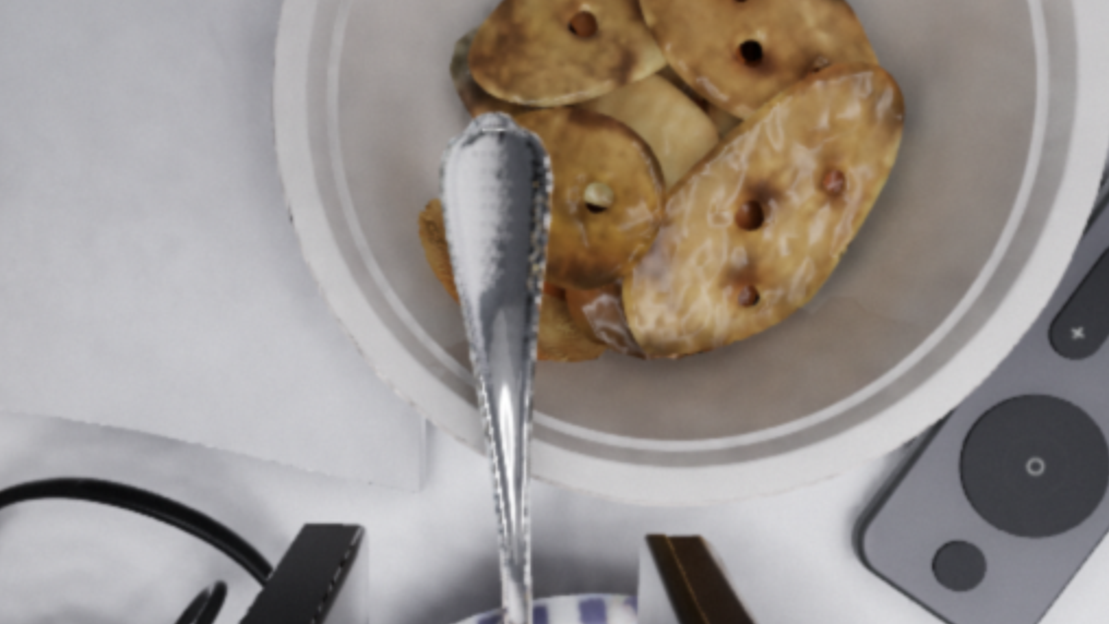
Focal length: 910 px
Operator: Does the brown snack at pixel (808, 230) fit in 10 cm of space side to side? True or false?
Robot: True
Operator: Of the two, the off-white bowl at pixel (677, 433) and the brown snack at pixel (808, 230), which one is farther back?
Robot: brown snack
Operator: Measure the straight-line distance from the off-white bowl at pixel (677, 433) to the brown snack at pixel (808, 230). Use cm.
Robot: 6.3
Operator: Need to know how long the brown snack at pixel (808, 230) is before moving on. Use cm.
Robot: 7.9
